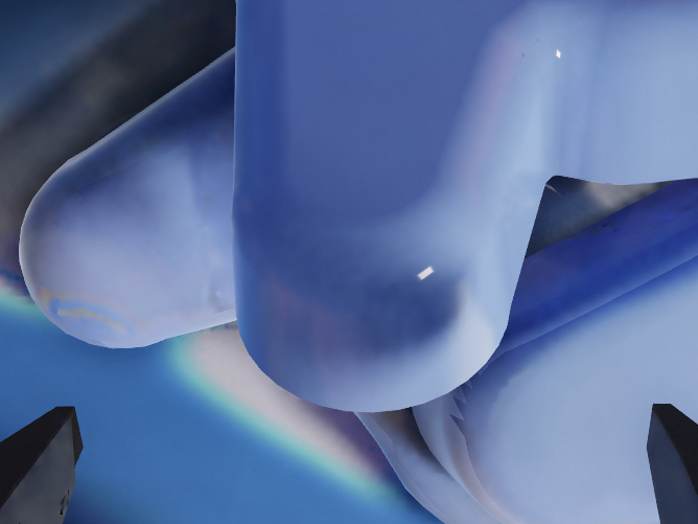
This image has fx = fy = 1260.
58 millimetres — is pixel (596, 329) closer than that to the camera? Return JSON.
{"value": false}

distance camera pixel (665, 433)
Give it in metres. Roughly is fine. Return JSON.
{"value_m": 0.09}

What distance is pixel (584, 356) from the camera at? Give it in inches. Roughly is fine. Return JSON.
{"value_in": 6}

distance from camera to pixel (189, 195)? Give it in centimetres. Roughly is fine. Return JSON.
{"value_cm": 16}

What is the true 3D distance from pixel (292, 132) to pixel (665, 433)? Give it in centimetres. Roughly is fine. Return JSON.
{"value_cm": 4}

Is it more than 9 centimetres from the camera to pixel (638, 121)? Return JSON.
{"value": true}

